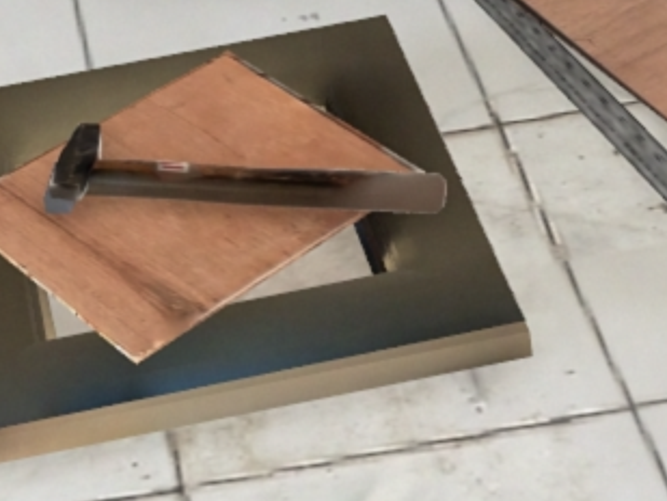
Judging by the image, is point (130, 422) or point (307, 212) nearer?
point (130, 422)

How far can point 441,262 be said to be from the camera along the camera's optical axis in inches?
47.53

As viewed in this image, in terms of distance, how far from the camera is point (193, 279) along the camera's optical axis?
1176 mm

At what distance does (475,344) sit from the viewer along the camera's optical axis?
1.184 m

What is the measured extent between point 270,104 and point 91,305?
0.779ft

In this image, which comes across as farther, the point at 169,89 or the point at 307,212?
the point at 169,89

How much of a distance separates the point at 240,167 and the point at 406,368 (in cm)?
18.2

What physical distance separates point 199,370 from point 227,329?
3.8 centimetres

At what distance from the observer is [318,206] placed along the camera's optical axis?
1.216 m

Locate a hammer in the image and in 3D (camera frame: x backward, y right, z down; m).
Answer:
[417, 191], at (-1.205, 0.056, -0.039)

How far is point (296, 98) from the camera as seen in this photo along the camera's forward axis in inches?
51.96

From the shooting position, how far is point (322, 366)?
1169mm

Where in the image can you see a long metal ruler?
(650,156)

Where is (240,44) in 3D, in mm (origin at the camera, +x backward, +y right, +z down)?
(-1387, -71, -158)

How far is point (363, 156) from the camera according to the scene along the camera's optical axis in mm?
1268

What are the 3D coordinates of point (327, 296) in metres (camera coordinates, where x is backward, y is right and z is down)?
(-1.190, -0.004, 0.031)

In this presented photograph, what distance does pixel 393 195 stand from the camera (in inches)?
47.48

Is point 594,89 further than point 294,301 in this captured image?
Yes

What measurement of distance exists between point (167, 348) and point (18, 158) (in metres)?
0.252
